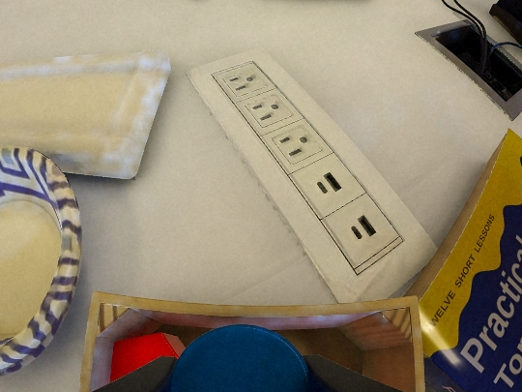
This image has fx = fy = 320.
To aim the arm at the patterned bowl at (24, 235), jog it 14 cm to the left and 1 cm up.
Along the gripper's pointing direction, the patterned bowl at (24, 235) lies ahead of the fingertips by 12 cm.
